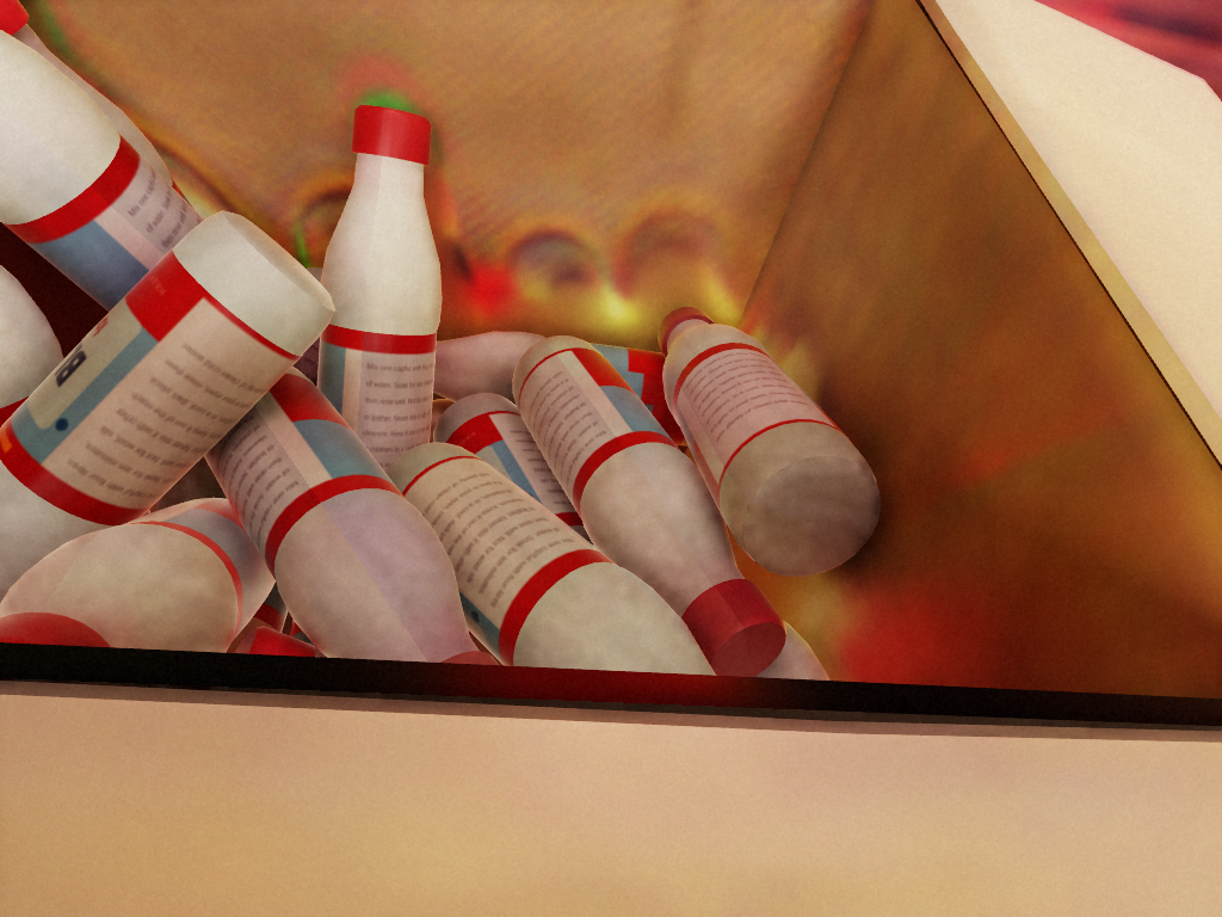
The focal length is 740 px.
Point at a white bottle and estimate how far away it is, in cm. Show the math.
Location: (718, 383)
Endpoints: (706, 484), (816, 402)
Size in pixels = sqrt((816 - 706)**2 + (484 - 402)**2) = 137 px
True size ~ 3.9 cm
Distance = focal length * true size / size in pixels = 740 * 3.9 / 137 = 21.1 cm
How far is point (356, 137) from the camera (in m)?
0.236
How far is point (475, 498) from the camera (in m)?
0.209
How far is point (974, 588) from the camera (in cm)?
15.2
